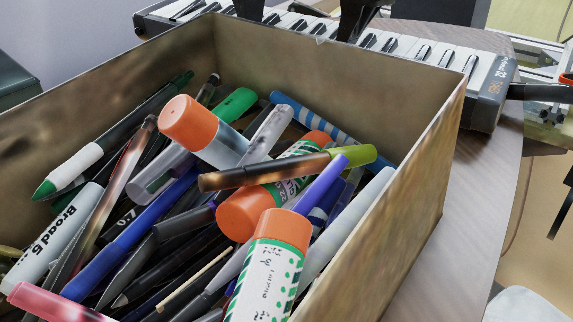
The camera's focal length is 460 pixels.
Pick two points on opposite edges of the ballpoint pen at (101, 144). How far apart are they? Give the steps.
True size ≈ 13.7 cm
Endpoints: (31, 200), (194, 73)
Apparent size = √((194 - 31)² + (200 - 73)²) = 207 px
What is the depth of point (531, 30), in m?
1.031
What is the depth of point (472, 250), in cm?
29.8
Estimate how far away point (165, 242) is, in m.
0.270
